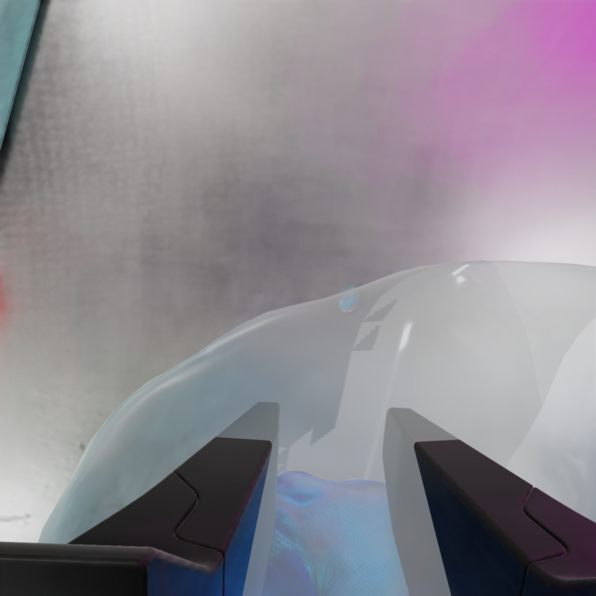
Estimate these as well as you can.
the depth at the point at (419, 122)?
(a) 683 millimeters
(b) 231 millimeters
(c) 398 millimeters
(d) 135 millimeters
d
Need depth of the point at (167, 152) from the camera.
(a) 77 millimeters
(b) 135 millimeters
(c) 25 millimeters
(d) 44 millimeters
b
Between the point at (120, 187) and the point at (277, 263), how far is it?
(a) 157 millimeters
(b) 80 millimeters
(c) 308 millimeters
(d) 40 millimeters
d
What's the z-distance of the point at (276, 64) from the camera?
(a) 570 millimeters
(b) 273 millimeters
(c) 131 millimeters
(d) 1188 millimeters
c
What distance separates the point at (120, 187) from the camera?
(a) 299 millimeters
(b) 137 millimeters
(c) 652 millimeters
b
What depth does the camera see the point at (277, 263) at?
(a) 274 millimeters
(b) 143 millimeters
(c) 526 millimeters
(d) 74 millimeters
b
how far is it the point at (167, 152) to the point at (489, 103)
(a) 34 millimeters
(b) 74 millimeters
b
